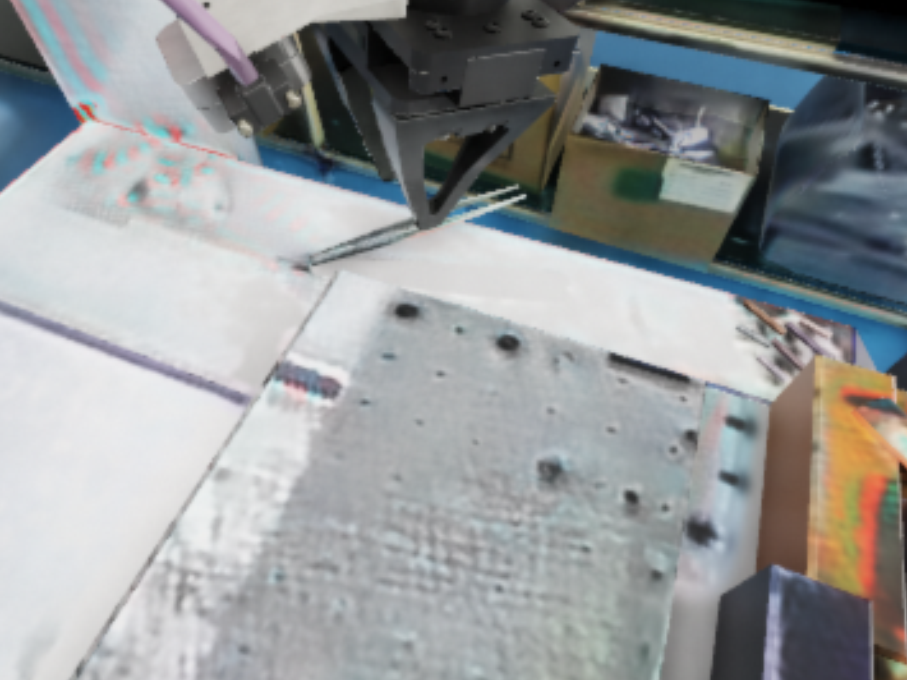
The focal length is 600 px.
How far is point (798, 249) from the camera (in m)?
0.995
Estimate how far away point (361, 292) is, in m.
0.231
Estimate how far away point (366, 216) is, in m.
0.322
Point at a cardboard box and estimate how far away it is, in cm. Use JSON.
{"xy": [670, 218], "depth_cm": 99.1}
